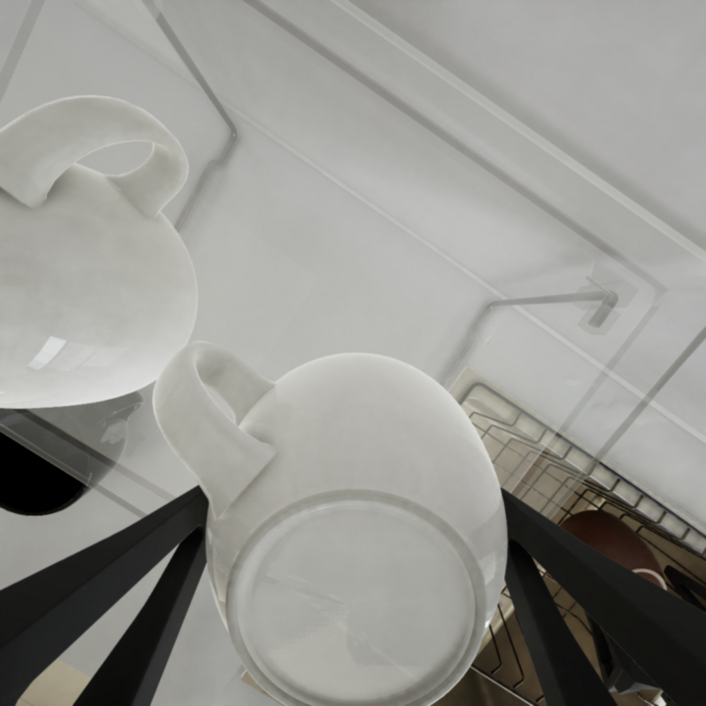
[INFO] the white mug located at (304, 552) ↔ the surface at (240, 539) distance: 0.6 inches
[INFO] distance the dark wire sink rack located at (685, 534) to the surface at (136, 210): 20.3 inches
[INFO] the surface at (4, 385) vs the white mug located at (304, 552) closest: the white mug located at (304, 552)
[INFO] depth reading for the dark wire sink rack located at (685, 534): 11.3 inches
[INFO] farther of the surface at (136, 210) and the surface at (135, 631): the surface at (136, 210)
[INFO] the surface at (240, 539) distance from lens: 2.5 inches
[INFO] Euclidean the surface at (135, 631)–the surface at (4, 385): 3.2 inches
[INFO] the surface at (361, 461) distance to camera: 2.5 inches
